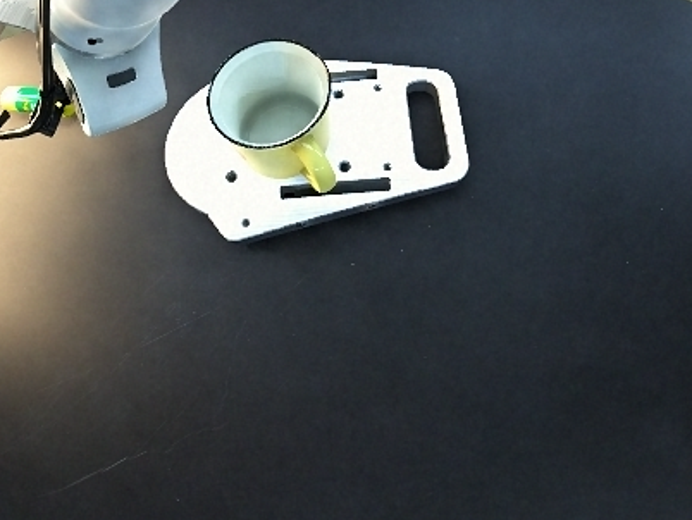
Operator: Say which is nearer to the lens: the point at 219,112 or the point at 257,138.
Robot: The point at 219,112.
Operator: Which is nearer to the camera, would you say: the point at 439,4 or the yellow cup at 265,80?
Robot: The yellow cup at 265,80.
Operator: Does the gap between the lens and the point at 377,86 exceed 90 centimeters?
Robot: No.
Operator: i need the depth for the point at 290,338
Robot: 39.0 centimeters.
Operator: What distance is the point at 508,138 from the camera at?
Robot: 41.4 centimeters.
Operator: Quick one: depth of the point at 672,482?
Robot: 34.9 centimeters.
Operator: Tell me how far it is between the yellow cup at 265,80 and the point at 219,112.
Robot: 6.7 centimeters.
